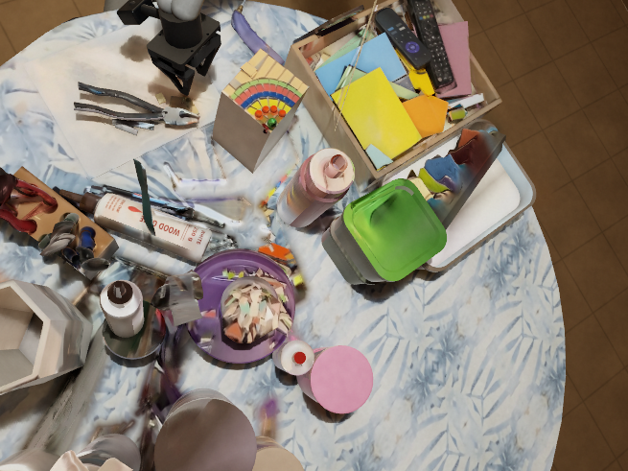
<question>Where along the depth axis is the spot at pixel (356, 367), counting from the camera (cm)? Digits only.</question>
<answer>72.7</answer>
<question>Compared with the spot at pixel (241, 101), is the spot at pixel (196, 95) farther from the camera? Yes or no?</question>
<answer>Yes</answer>
<question>For this image, determine the depth of the spot at pixel (577, 425). I need it in cm. Digits only.</question>
<answer>182.0</answer>
<question>the depth at the mosaic topped block seen at (244, 129) (cm)? Digits only.</question>
<answer>76.5</answer>
<question>Out of the white glue bottle seen at (192, 241) and the spot at pixel (210, 101), which one is the farther away?</question>
<answer>spot at pixel (210, 101)</answer>
<question>Which is nearer in depth, the spot at pixel (36, 33) or the spot at pixel (176, 100)?</question>
<answer>spot at pixel (176, 100)</answer>
